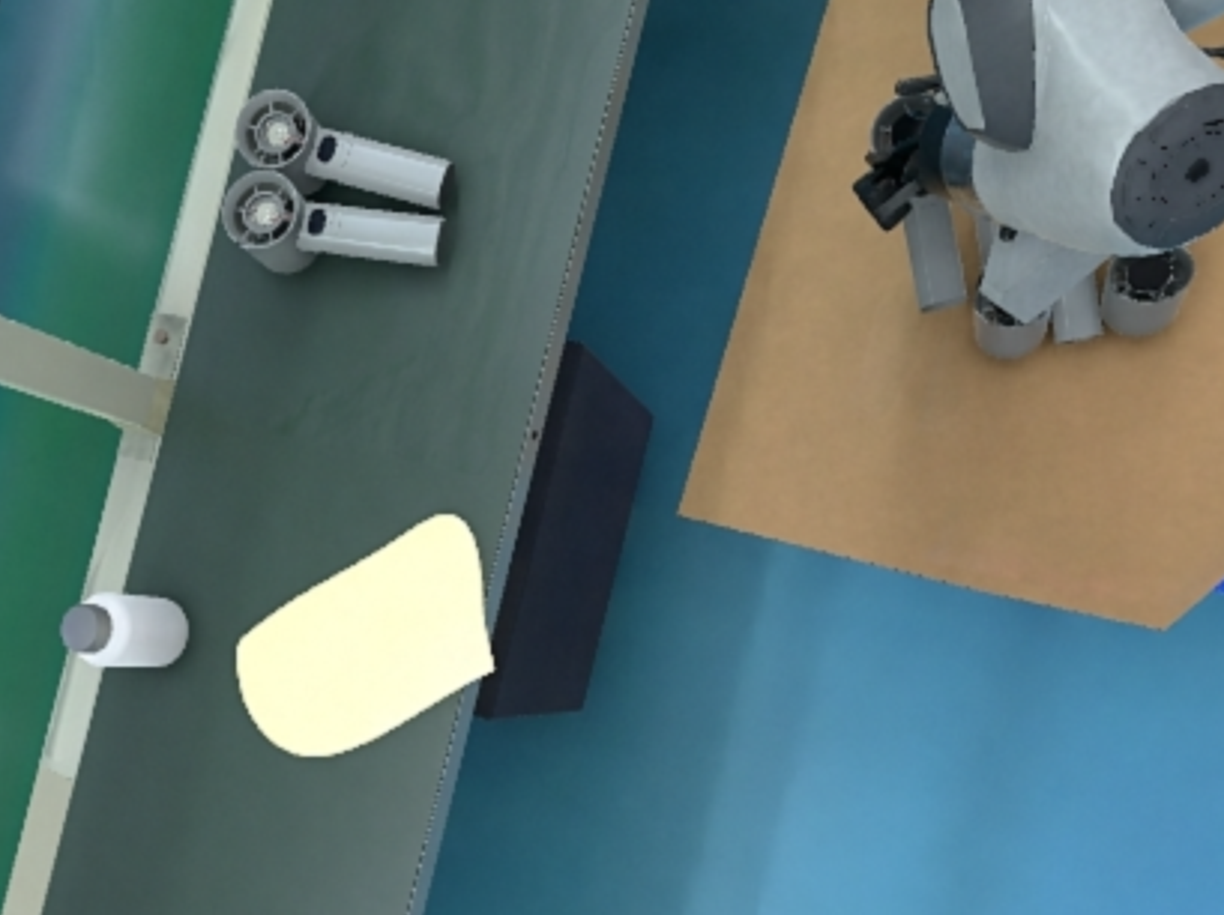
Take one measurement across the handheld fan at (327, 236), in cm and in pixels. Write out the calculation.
Real size: about 16.0 cm
Endpoints: (221, 206), (433, 266)
Apparent size = sqrt((433 - 221)^2 + (266 - 206)^2) = 220 px
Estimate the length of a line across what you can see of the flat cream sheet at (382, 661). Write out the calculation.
Real size: about 11.6 cm
Endpoints: (334, 577), (413, 714)
Apparent size = sqrt((413 - 334)^2 + (714 - 577)^2) = 158 px
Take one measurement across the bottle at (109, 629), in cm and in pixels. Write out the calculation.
Real size: about 9.2 cm
Endpoints: (59, 629), (188, 629)
Apparent size = 188 - 59 = 129 px
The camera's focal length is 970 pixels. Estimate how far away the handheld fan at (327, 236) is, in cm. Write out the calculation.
Distance = focal length * real size / apparent size = 970 * 16.0 / 220 = 70.5 cm
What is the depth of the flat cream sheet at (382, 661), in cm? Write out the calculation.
Distance = focal length * real size / apparent size = 970 * 11.6 / 158 = 71.2 cm
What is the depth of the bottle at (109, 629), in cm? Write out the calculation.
Distance = focal length * real size / apparent size = 970 * 9.2 / 129 = 69.2 cm
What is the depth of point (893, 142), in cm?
73.0
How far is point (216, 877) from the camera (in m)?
0.715
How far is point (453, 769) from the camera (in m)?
0.677
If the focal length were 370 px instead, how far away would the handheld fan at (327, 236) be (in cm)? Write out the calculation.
Distance = focal length * real size / apparent size = 370 * 16.0 / 220 = 26.9 cm
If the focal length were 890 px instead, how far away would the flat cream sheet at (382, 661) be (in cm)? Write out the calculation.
Distance = focal length * real size / apparent size = 890 * 11.6 / 158 = 65.3 cm
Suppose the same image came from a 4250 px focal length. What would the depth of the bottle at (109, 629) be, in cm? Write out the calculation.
Distance = focal length * real size / apparent size = 4250 * 9.2 / 129 = 303.1 cm
